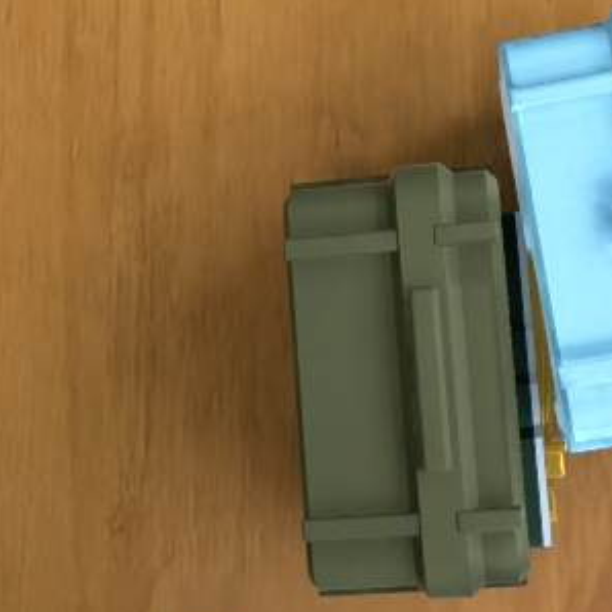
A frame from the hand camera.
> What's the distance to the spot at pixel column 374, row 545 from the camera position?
24.6 cm
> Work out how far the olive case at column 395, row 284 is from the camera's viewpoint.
24.7 cm
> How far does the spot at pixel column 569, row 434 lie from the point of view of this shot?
24.2 cm
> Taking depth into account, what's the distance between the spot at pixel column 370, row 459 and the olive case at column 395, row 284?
3.8 cm
